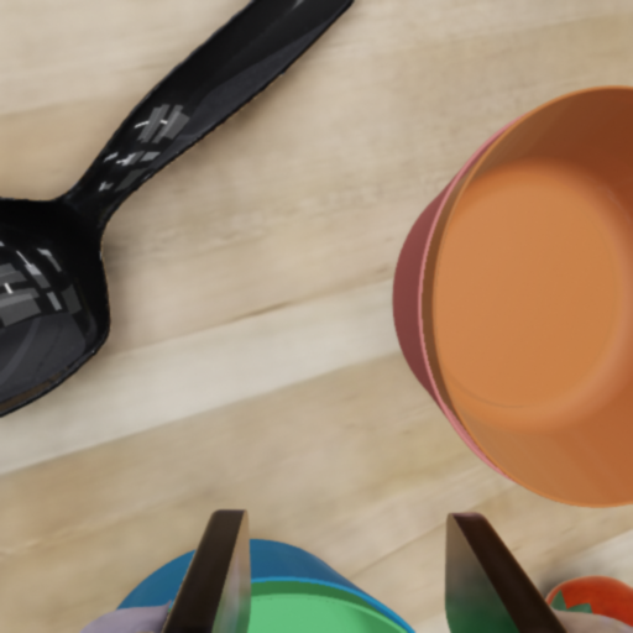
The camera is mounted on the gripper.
Given the point at [396, 350] and the point at [41, 84], the farther one from the lens is the point at [396, 350].
From the viewpoint of this photo, the black spoon at [57, 312] is 6 in away.
Looking through the camera, the point at [265, 437] is about 7 in away.
distance from the point at [41, 84] to the black spoon at [57, 312] is roughly 3 in
The estimated depth of the point at [80, 535] from the camera is 7 in.
In this image, the depth of the point at [85, 561] is roughly 7 in.
The 3D distance between the point at [80, 535] and the point at [265, 437] comes to 3 in.
